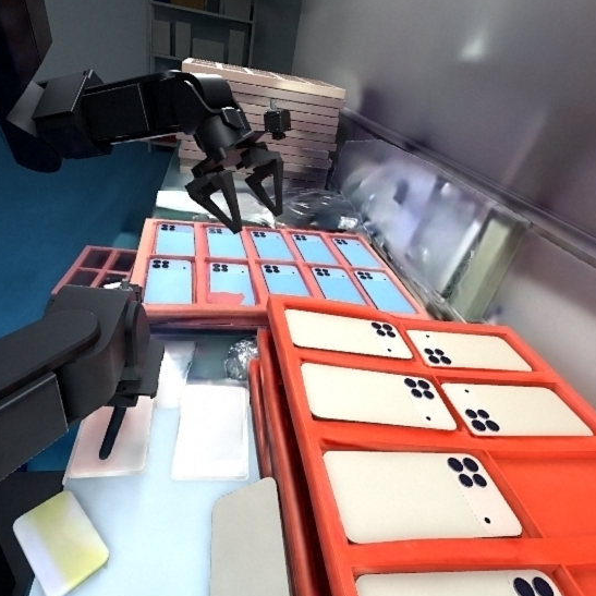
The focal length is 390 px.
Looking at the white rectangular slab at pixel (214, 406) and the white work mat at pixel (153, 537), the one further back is the white rectangular slab.
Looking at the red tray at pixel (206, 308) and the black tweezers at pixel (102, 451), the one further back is the red tray.
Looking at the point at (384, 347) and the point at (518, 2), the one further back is the point at (518, 2).
